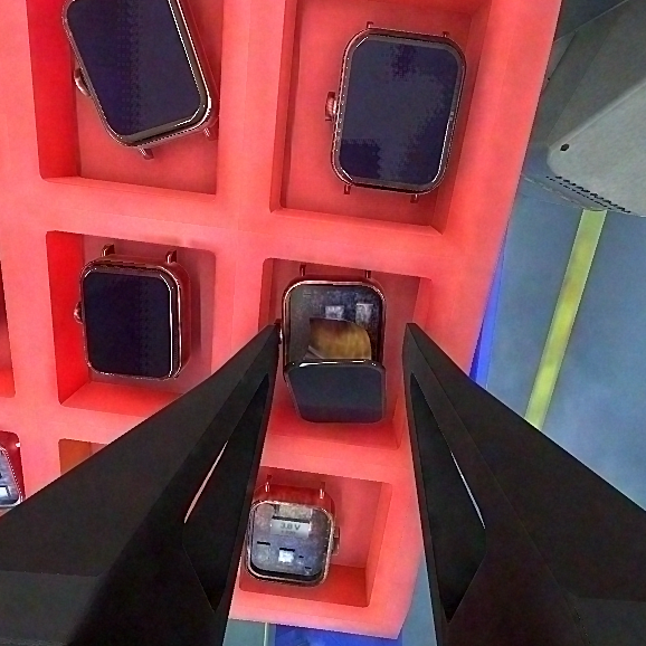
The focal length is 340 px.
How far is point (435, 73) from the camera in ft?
0.260

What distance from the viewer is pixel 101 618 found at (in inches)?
1.82

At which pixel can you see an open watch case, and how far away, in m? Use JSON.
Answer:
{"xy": [281, 551], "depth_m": 0.173}

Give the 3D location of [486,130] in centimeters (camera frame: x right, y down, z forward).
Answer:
(4.7, -5.6, 8.4)

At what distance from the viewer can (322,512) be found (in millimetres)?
163

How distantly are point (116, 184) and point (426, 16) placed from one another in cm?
11.2

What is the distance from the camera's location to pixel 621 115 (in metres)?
0.363

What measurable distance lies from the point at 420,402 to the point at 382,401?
1.03 inches

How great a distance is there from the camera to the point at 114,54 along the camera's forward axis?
0.271 feet

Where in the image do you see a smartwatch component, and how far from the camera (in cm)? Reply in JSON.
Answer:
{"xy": [338, 353], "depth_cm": 11.4}

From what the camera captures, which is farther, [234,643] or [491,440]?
[234,643]

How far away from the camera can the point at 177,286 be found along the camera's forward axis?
11.7cm

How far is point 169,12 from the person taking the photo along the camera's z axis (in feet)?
0.251

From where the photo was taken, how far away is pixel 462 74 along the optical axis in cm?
7.9

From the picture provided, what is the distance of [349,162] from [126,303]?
88 mm

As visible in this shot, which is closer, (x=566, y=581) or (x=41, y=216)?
(x=566, y=581)

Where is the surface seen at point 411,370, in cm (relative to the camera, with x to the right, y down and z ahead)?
(2.5, 1.0, 10.1)

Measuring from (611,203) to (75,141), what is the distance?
0.645 metres
